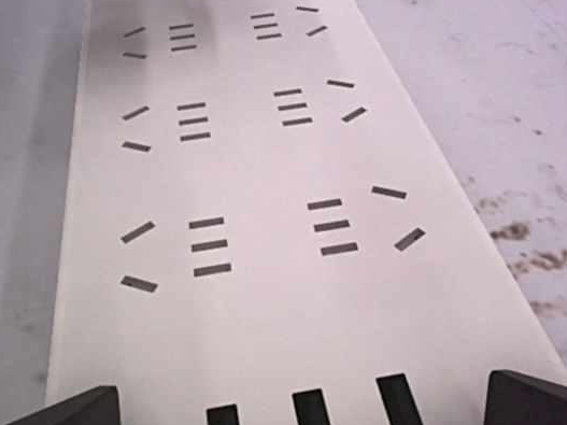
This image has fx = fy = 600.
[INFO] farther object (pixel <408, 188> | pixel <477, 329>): Pixel <408, 188>
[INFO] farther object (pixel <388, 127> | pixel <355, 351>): Pixel <388, 127>
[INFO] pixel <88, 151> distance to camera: 0.142 meters
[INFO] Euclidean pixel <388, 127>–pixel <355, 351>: 0.062 meters
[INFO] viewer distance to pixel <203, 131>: 0.146 meters
